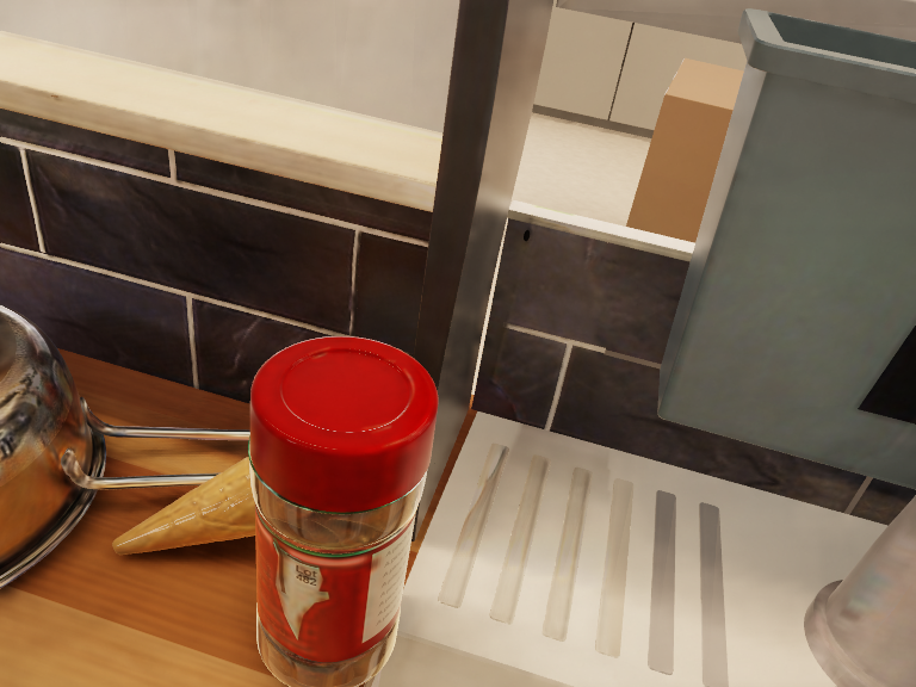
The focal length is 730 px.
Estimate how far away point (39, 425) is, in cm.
23.1
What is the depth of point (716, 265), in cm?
21.9
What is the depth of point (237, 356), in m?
0.300
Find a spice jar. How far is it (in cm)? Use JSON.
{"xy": [344, 600], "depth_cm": 18.8}
